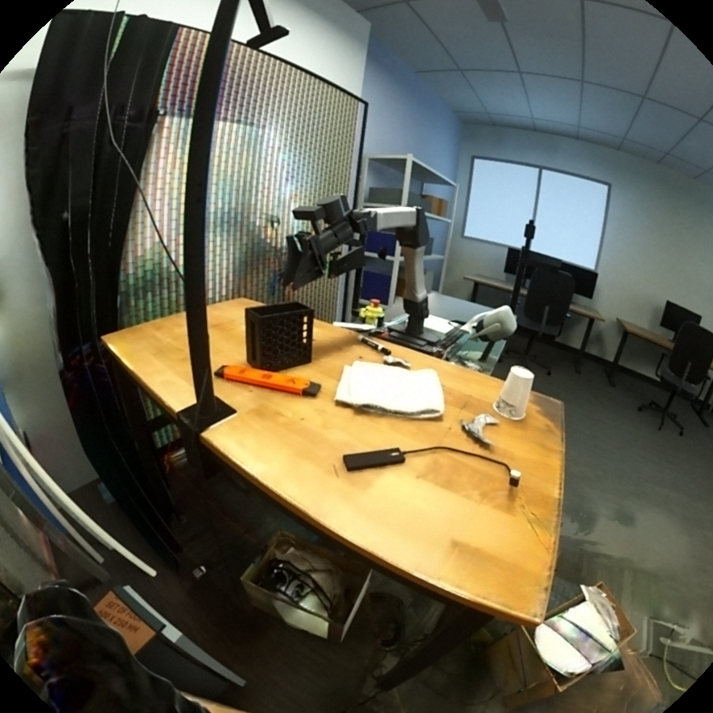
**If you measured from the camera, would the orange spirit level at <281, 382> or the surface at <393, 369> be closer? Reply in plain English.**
It looks like the orange spirit level at <281, 382> is nearer.

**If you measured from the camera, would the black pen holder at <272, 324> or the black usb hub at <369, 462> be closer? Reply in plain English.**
It looks like the black usb hub is nearer.

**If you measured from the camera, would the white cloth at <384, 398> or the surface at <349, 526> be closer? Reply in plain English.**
It looks like the surface at <349, 526> is nearer.

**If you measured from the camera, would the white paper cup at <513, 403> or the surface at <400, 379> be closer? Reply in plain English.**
It looks like the white paper cup at <513, 403> is nearer.

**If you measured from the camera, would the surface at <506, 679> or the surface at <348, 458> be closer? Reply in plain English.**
It looks like the surface at <348, 458> is nearer.

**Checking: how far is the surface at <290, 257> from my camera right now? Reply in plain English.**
Approximately 27.6 inches.

